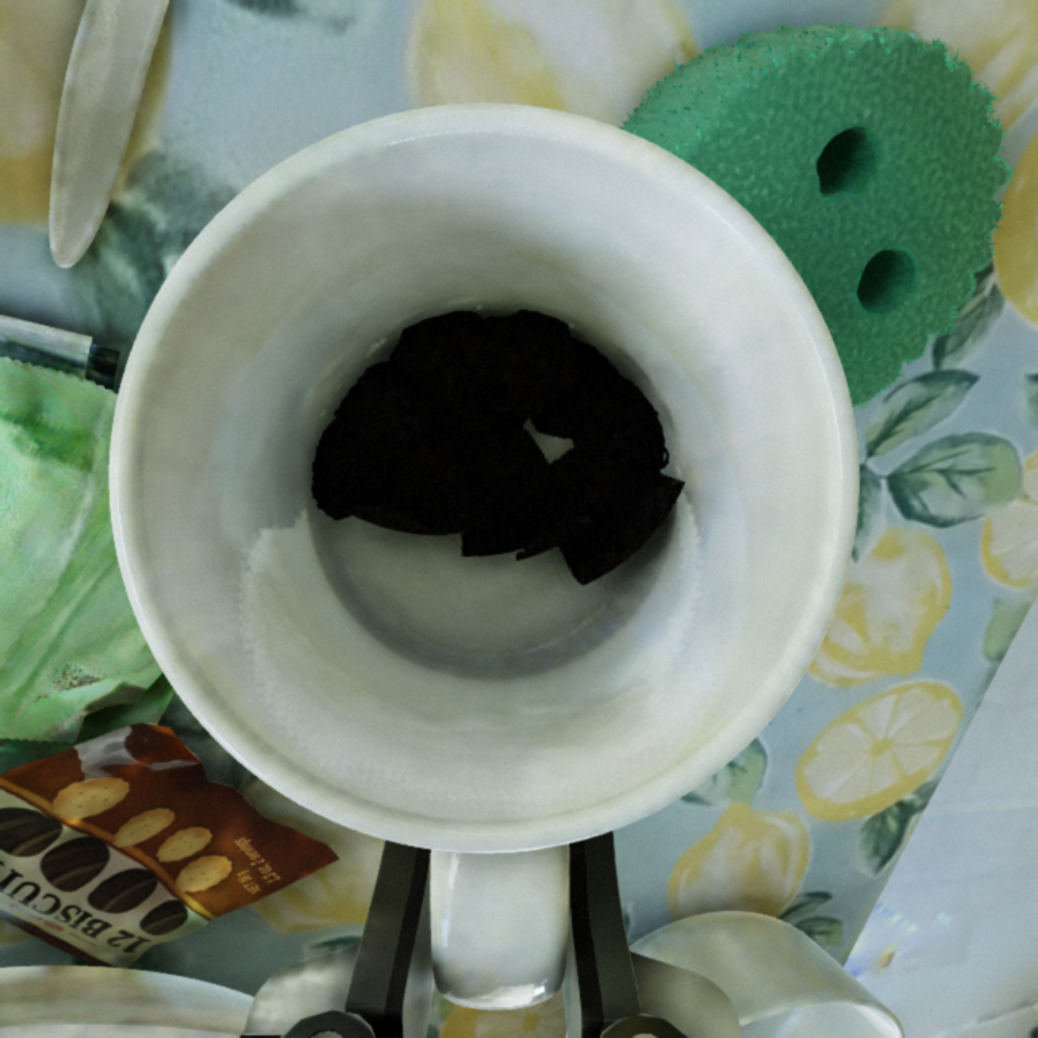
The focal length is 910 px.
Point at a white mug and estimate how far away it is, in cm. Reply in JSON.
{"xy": [227, 375], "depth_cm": 12.2}
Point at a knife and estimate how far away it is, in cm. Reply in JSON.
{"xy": [75, 216], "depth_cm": 20.4}
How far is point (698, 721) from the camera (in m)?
0.110
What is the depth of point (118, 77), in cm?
19.3
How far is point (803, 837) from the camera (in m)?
0.401
